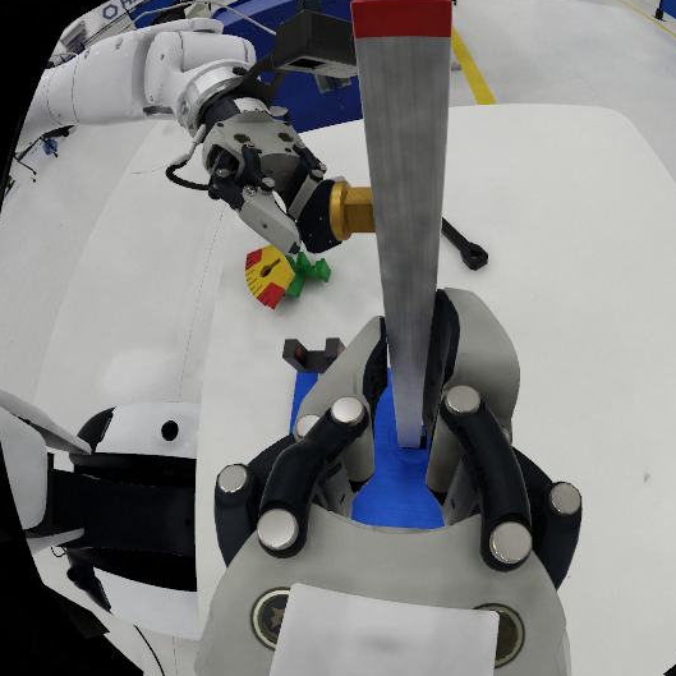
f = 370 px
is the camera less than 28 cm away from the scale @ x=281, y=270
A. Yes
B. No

B. No

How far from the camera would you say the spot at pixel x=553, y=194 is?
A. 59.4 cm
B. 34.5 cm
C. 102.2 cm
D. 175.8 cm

B. 34.5 cm

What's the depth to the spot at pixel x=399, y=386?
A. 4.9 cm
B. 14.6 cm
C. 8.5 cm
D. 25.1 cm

B. 14.6 cm

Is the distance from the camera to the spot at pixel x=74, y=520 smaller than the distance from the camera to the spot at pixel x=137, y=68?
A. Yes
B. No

B. No

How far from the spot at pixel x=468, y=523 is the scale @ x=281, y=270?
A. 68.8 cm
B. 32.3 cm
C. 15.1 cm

B. 32.3 cm

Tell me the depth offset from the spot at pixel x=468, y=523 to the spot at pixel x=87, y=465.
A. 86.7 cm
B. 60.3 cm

A. 86.7 cm

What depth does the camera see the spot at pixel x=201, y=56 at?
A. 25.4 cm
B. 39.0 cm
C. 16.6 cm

A. 25.4 cm

